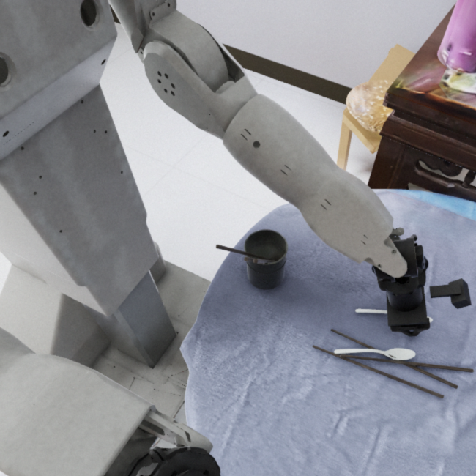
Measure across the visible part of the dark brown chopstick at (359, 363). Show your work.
Physical size ≈ 24.8 cm
Endpoints: (312, 345), (443, 397)
Size in the image = √((443 − 312)² + (397 − 345)²) = 141 px
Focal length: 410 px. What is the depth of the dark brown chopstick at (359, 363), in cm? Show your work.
Depth = focal length × physical size ÷ size in the image = 410 × 24.8 ÷ 141 = 72.1 cm
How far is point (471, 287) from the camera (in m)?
0.85
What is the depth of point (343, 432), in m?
0.69
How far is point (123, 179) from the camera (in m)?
0.65
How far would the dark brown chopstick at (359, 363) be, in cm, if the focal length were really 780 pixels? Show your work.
Depth = focal length × physical size ÷ size in the image = 780 × 24.8 ÷ 141 = 137.2 cm
